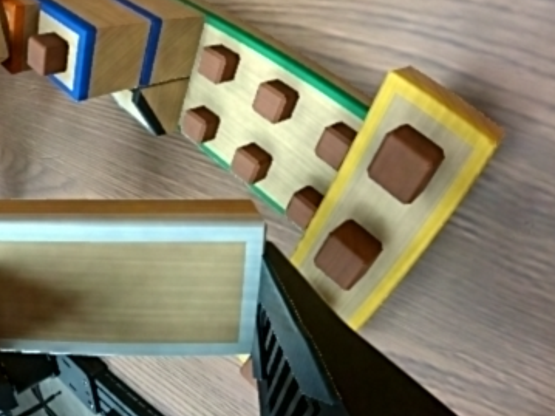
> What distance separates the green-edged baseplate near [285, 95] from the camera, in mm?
174 mm
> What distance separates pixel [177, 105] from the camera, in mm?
215 mm
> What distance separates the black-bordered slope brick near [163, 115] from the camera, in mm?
211 mm
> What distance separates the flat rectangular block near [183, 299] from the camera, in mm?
91 mm
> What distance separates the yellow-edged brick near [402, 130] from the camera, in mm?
106 mm
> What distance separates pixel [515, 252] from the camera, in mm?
166 mm
